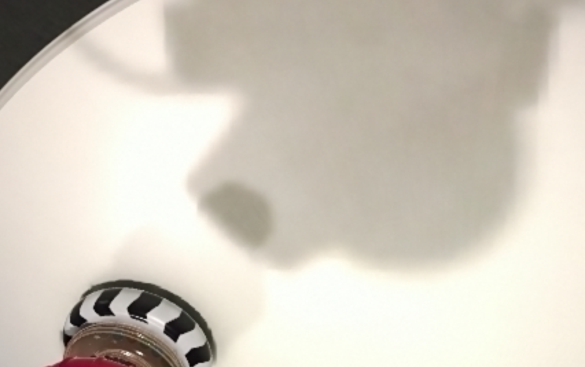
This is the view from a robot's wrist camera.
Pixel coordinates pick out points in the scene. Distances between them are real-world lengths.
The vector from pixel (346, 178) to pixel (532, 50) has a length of 11.9 centimetres.
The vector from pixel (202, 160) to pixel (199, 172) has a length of 0.9 centimetres.
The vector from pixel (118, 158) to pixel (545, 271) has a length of 26.4 centimetres.
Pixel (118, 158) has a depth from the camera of 39.0 centimetres.
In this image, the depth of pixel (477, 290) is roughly 38.9 centimetres.
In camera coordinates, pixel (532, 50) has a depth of 31.4 centimetres.
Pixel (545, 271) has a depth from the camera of 37.4 centimetres.
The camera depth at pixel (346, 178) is 36.7 centimetres.
